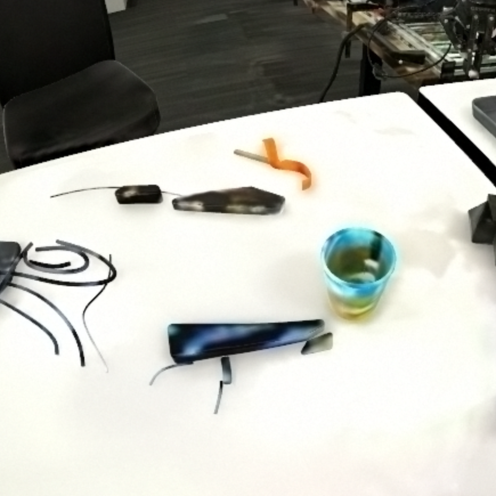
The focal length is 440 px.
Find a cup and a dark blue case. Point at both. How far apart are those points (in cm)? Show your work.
Cup: pixel (364, 270), depth ≈ 46.3 cm
Dark blue case: pixel (205, 339), depth ≈ 41.1 cm
Difference across the image ≈ 17.4 cm
Depth difference = 46.3 - 41.1 = 5.2 cm
Total distance = √(difference across the image² + depth difference²) = √(17.4² + 5.2²) = 18.2 cm
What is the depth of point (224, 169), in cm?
63.4
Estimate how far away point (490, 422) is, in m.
0.346
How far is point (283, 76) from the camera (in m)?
2.466
